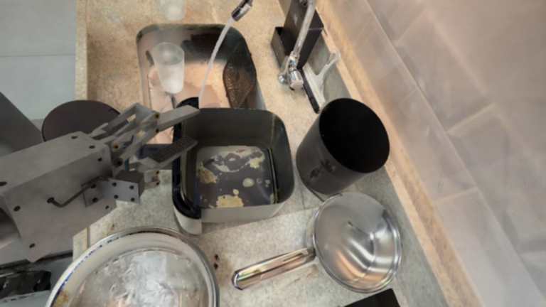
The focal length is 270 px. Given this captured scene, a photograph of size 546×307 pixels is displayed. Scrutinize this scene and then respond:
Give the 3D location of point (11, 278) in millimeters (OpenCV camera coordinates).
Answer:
(-967, 464, 993)

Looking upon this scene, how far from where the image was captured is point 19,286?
3.249 feet

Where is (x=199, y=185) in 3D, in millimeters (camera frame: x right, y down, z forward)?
(-152, 65, 555)

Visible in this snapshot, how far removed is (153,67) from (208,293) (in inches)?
27.51

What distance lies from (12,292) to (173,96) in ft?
3.107

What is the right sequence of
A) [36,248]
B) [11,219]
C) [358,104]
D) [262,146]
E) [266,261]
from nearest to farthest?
[11,219]
[36,248]
[266,261]
[358,104]
[262,146]

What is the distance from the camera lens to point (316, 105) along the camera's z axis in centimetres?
71.5

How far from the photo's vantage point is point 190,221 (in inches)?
16.47

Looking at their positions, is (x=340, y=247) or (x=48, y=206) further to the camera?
(x=340, y=247)

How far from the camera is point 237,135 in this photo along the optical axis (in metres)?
0.614

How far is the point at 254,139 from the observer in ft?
2.052

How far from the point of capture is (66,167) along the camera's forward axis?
8.62 inches

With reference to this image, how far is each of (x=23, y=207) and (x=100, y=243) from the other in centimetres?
20.2

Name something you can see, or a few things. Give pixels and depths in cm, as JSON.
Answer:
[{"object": "black canister", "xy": [337, 167], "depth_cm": 47.6}, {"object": "squeegee", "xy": [310, 77], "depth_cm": 73.3}, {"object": "translucent cup", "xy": [166, 51], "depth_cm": 76.7}, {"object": "steel saucepan", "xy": [362, 251], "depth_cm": 56.1}]

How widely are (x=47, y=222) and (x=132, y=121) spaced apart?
0.129 meters

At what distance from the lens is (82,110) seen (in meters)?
0.534

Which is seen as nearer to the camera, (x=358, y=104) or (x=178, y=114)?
(x=178, y=114)

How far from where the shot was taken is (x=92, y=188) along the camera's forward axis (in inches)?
9.81
